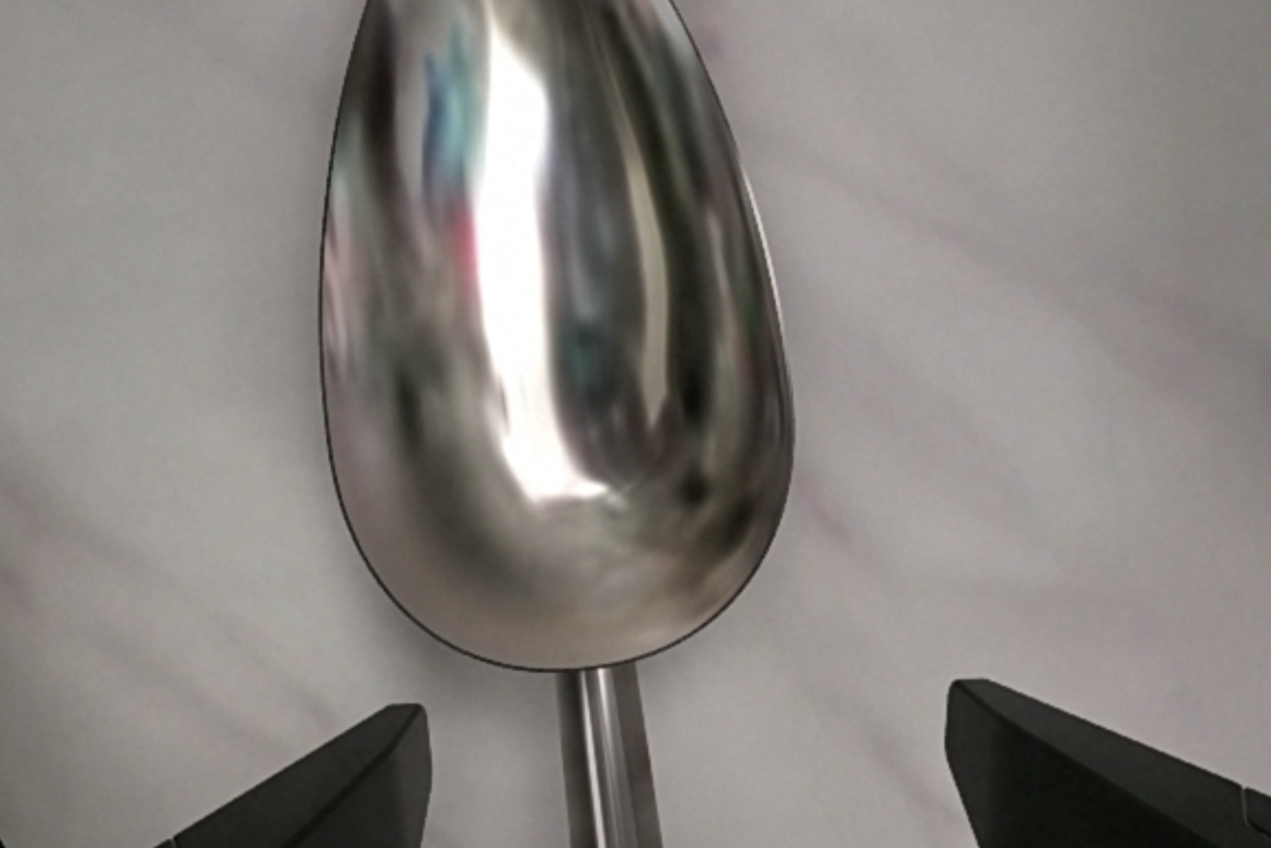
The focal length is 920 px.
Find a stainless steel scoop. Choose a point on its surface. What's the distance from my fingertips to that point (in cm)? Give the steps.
Where the fingertips would meet: pixel (690, 734), depth ≈ 10.9 cm
Stainless steel scoop: pixel (489, 353), depth ≈ 23.4 cm
Ahead = object depth - fingertip depth = 23.4 - 10.9 = 12.5 cm
Right of the fingertips ≈ -4.6 cm
Down from the fingertips ≈ -6.4 cm
Total distance = sqrt(ahead^2 + right^2 + down^2) = sqrt(12.5^2 + (-4.6)^2 + (-6.4)^2) = 14.8 cm
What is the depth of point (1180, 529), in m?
0.269
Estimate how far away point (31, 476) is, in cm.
22.1
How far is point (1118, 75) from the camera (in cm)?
26.3
